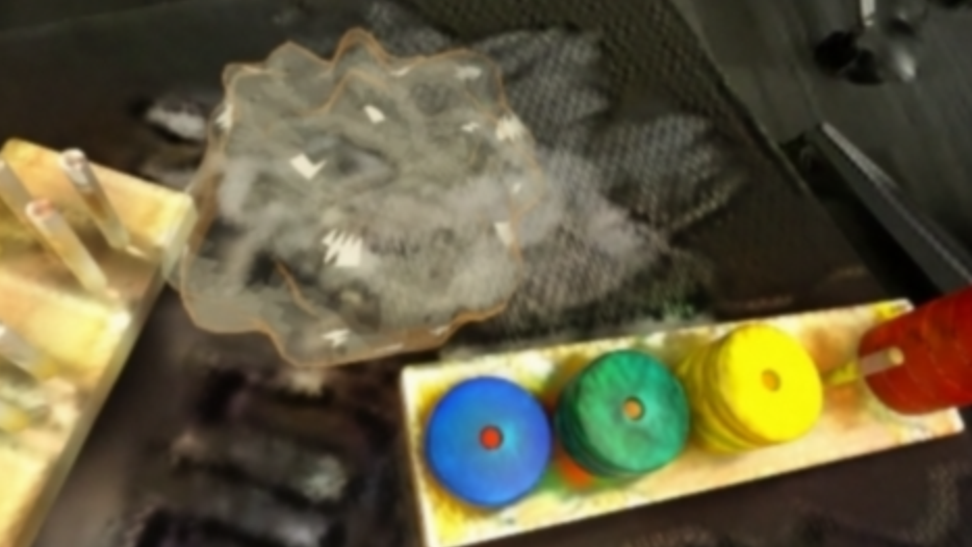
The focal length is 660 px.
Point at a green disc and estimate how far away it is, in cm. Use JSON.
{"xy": [654, 429], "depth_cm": 19.2}
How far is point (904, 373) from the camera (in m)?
0.228
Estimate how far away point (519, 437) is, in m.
0.191
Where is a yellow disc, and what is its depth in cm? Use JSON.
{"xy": [800, 408], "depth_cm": 19.6}
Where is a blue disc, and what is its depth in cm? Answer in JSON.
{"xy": [458, 435], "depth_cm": 18.6}
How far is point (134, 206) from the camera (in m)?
0.196
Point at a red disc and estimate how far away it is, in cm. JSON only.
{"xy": [887, 333], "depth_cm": 23.7}
